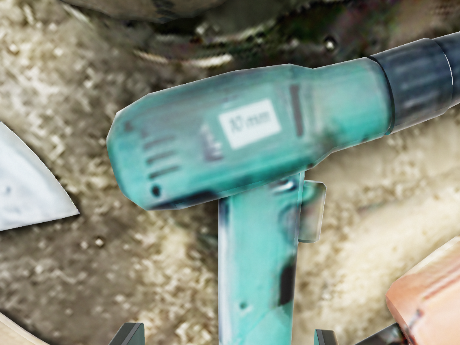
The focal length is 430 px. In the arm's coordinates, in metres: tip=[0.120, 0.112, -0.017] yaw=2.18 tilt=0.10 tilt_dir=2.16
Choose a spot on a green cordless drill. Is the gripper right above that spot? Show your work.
Green cordless drill: at (281, 111)
Spot straight below the gripper: (229, 289)
Gap right in the picture ~ 0.021 m
Gap up in the picture ~ 0.088 m
Picture right, in the arm's axes = (cos(yaw), sin(yaw)) = (cos(2.18), sin(2.18)) = (-0.572, 0.820)
Picture up, in the arm's axes = (-sin(yaw), cos(yaw)) = (-0.820, -0.572)
Move = gap right * picture right + gap up * picture up = 0.021 * (-0.572, 0.820) + 0.088 * (-0.820, -0.572) = (-0.084, -0.033) m
Goal = tip + move = (0.120, 0.112) + (-0.084, -0.033) = (0.036, 0.079) m
Length of the move = sqrt((-0.084)**2 + (-0.033)**2) = 0.090 m
Lined up (within 0.02 m)? 0.090 >= 0.02, so no
